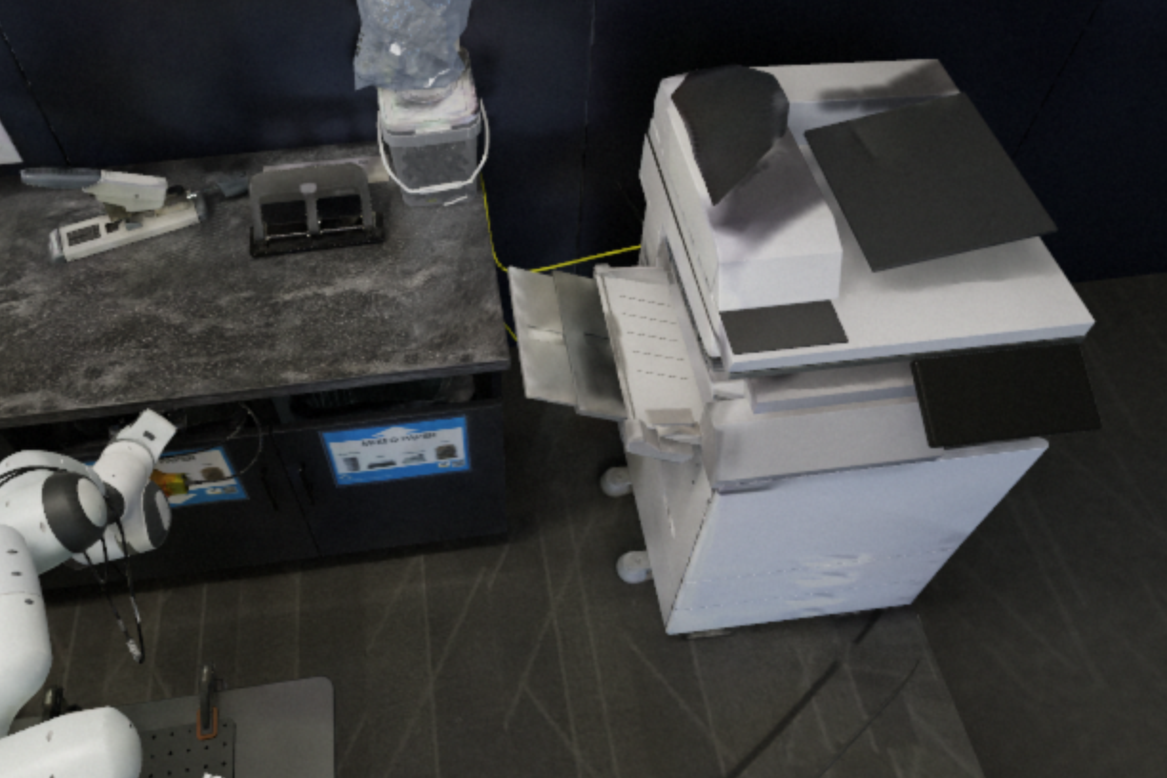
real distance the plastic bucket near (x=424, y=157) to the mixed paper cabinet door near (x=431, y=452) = 2.0 ft
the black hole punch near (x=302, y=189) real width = 0.8 ft
